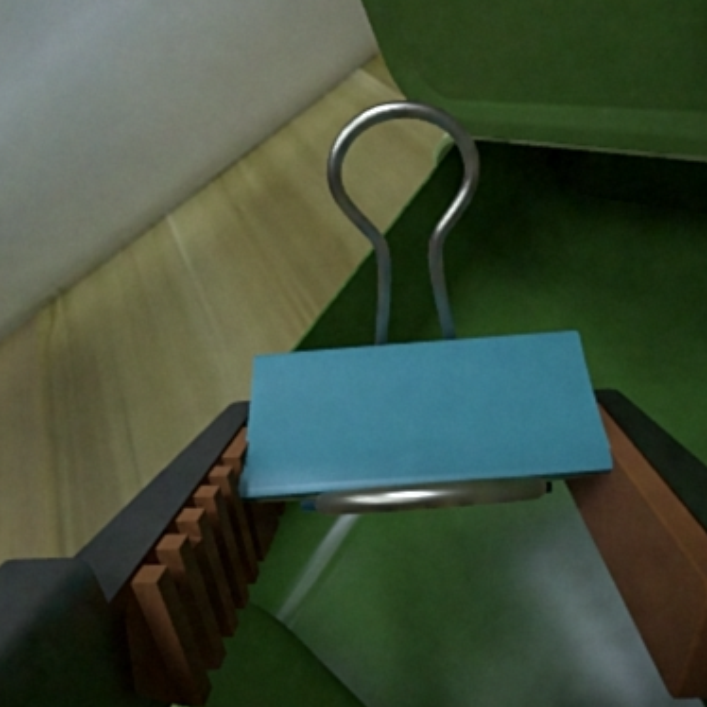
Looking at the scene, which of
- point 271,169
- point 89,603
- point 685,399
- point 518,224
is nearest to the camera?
point 89,603

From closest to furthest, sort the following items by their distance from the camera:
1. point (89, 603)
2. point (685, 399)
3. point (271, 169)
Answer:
1. point (89, 603)
2. point (685, 399)
3. point (271, 169)

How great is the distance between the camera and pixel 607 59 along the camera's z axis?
0.098 m

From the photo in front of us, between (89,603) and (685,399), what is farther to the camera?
(685,399)

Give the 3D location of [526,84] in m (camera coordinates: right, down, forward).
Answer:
(0.040, -0.057, 0.114)

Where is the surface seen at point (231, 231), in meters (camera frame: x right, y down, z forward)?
(-0.072, -0.069, 0.334)

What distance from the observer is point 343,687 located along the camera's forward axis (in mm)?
128

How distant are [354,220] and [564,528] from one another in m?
0.113

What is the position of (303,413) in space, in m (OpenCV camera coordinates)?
(-0.006, 0.009, 0.062)

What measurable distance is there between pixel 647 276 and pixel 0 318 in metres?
0.416

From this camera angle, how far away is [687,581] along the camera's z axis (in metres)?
0.034

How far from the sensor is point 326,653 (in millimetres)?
139

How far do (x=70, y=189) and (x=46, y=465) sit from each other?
18.2cm

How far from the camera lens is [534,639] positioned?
0.373ft

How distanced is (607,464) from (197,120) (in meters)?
0.374

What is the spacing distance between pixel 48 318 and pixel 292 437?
382 millimetres

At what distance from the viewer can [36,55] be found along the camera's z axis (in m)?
0.324

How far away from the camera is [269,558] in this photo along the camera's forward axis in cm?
15.6

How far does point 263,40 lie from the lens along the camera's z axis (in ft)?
1.168

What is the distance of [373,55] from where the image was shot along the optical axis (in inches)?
15.02

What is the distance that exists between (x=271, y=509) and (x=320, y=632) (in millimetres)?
104

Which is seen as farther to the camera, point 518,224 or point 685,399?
point 518,224
